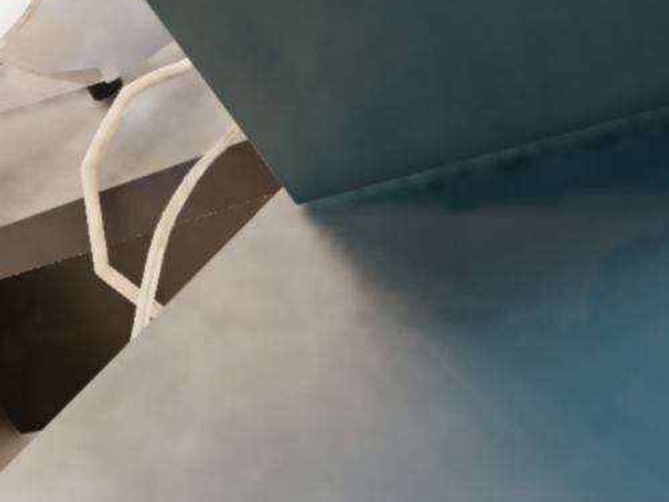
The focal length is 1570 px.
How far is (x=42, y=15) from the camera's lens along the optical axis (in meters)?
0.559

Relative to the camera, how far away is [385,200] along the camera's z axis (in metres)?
0.326

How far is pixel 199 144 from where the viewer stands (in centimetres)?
47.0

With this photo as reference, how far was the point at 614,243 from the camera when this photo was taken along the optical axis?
233 mm

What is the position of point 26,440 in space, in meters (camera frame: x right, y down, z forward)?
(-0.286, 0.176, 1.467)

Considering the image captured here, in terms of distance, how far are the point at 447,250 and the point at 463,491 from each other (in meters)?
0.087

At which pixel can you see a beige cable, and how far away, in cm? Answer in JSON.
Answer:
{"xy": [178, 70], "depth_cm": 53.8}

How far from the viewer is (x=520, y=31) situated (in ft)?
0.918

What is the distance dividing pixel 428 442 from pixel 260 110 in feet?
0.488

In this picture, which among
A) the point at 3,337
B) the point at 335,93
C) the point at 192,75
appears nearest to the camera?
the point at 335,93

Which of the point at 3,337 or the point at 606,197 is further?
the point at 3,337

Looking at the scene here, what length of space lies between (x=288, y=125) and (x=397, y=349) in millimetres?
106

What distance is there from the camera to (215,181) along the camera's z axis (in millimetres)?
458

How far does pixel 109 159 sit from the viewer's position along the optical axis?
0.528 meters

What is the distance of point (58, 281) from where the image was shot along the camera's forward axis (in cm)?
127.6

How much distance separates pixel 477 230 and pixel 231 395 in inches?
2.07

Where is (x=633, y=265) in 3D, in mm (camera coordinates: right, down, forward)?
(42, 2, 222)

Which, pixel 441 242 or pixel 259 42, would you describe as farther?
pixel 259 42
